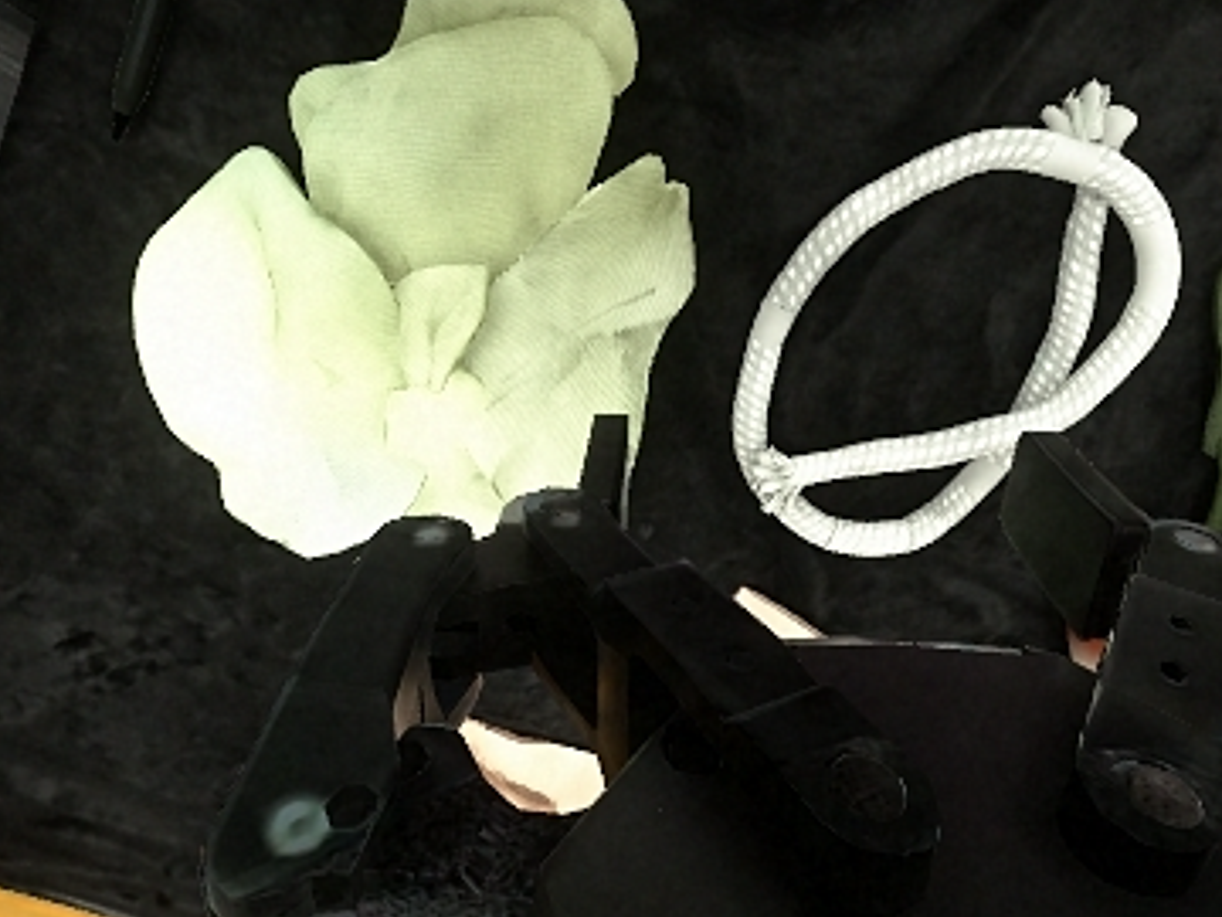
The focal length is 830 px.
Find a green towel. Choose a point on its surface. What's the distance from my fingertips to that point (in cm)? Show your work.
Where the fingertips would meet: pixel (809, 445), depth ≈ 17.4 cm
Green towel: pixel (473, 388), depth ≈ 27.9 cm
Forward = object depth - fingertip depth = 27.9 - 17.4 = 10.5 cm
Right of the fingertips ≈ -9.0 cm
Down from the fingertips ≈ -1.7 cm
Distance = sqrt(forward^2 + right^2 + down^2) = sqrt(10.5^2 + (-9.0)^2 + (-1.7)^2) = 13.9 cm
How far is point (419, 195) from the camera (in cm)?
26.6
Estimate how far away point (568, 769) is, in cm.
37.8
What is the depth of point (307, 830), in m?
0.074
